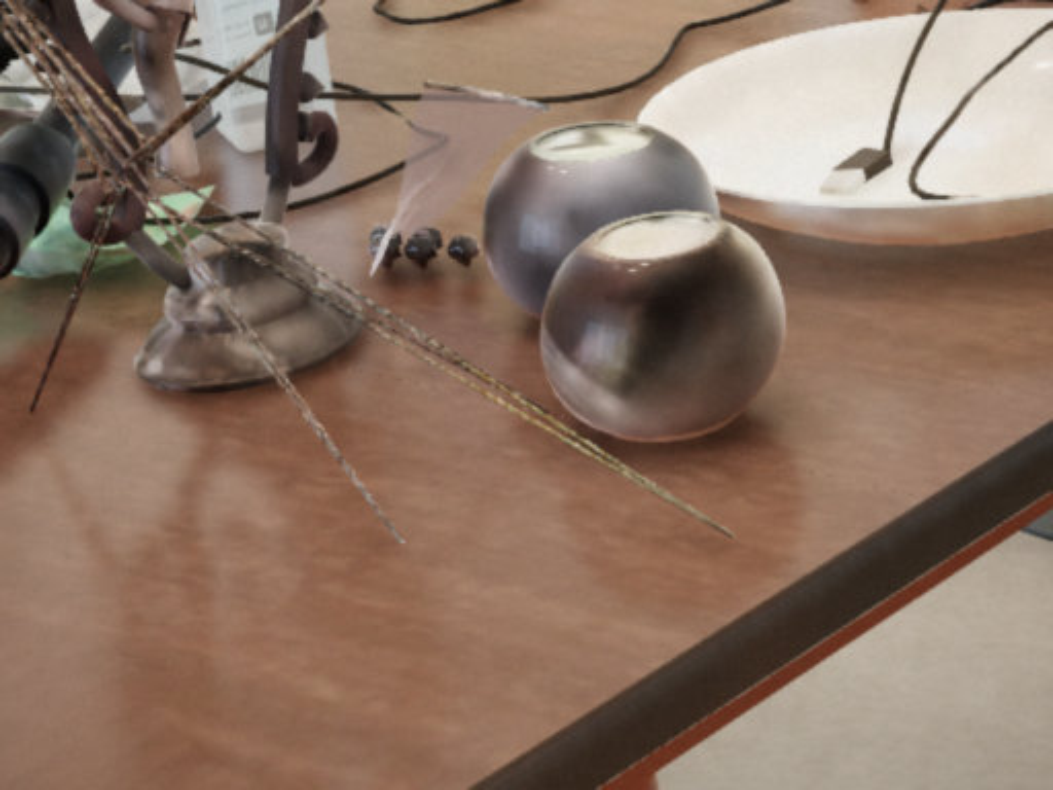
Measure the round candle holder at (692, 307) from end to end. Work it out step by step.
True span ≈ 7.4 cm
Edges: (541, 327), (785, 327)
Span in the image = 785 - 541 = 244 px
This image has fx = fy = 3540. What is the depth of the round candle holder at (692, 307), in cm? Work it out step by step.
Depth = focal length * true span / span in the image = 3540 * 7.4 / 244 = 107.4 cm
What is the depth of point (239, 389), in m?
1.166
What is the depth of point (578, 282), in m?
1.072
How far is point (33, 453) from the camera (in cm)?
113.8
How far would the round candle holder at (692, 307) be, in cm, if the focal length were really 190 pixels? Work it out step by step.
Depth = focal length * true span / span in the image = 190 * 7.4 / 244 = 5.8 cm
